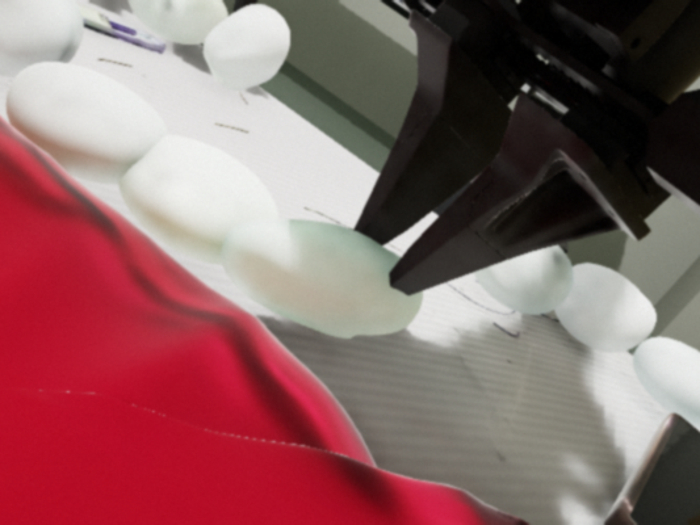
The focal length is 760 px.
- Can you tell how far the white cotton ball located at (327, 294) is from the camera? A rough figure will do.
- Approximately 24 cm.
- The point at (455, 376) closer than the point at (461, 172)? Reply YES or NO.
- NO
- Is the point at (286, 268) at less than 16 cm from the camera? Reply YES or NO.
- NO
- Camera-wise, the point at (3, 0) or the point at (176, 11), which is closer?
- The point at (3, 0) sits closer.
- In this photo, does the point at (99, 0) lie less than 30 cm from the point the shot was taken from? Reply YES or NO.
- NO
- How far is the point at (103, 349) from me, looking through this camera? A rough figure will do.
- That's 15 cm.
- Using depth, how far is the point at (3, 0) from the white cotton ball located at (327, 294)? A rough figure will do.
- About 17 cm.
